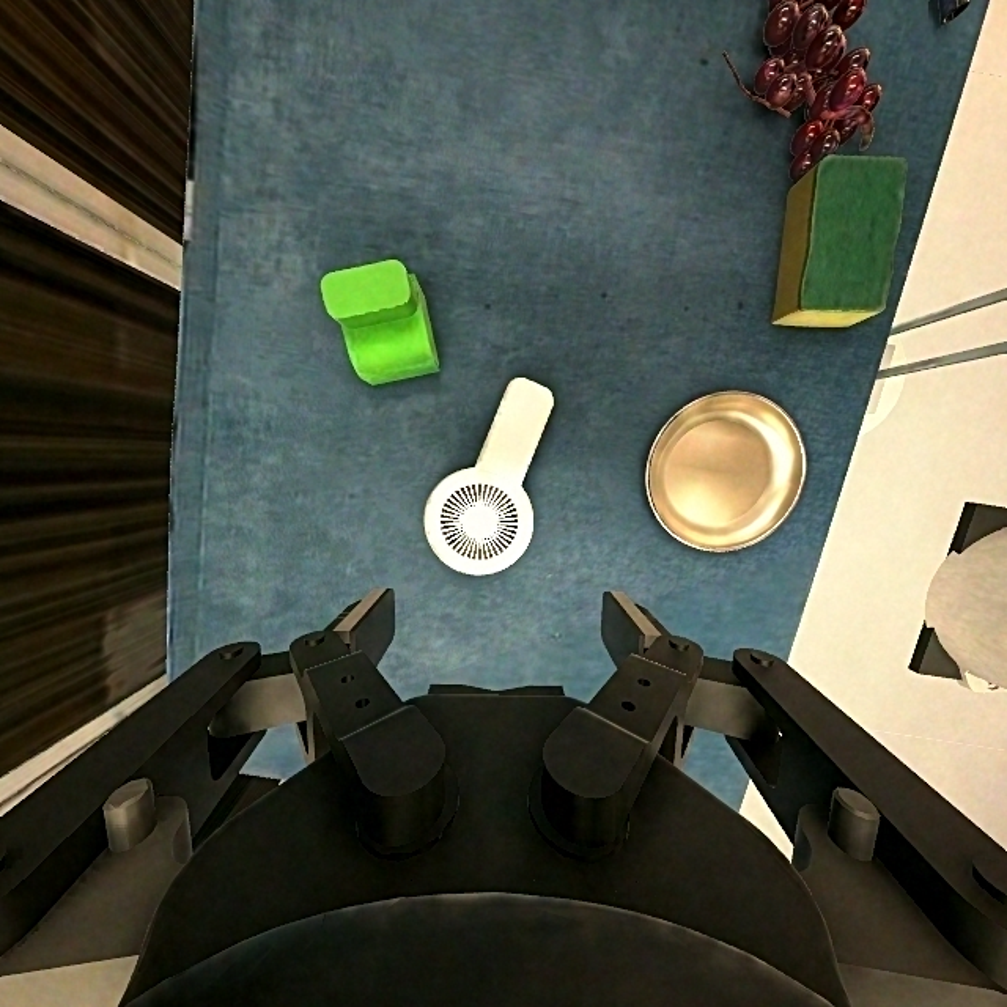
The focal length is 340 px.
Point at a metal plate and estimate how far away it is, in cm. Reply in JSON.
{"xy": [721, 485], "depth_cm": 31.0}
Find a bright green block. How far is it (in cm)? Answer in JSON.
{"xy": [390, 332], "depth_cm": 25.7}
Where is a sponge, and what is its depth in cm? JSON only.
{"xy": [815, 266], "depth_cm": 25.9}
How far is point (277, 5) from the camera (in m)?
0.26
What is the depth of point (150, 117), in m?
0.37
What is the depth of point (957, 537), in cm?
31.8
